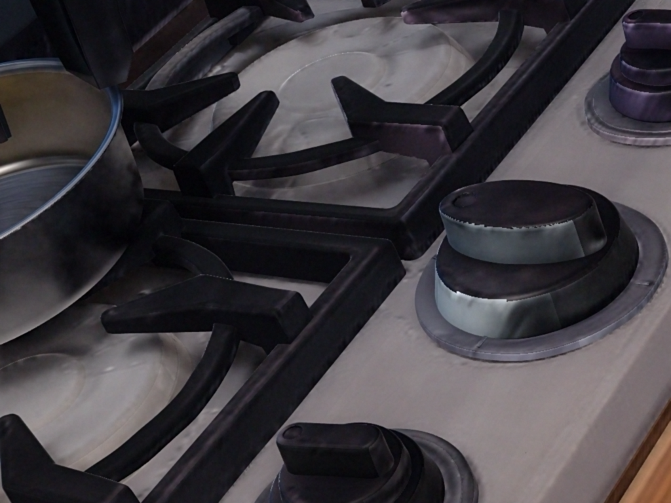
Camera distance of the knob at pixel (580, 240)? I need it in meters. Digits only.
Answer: 0.394
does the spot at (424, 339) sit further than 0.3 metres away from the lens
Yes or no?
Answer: Yes.
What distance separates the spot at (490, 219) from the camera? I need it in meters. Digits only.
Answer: 0.400
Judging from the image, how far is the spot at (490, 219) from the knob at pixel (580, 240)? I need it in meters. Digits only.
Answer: 0.021
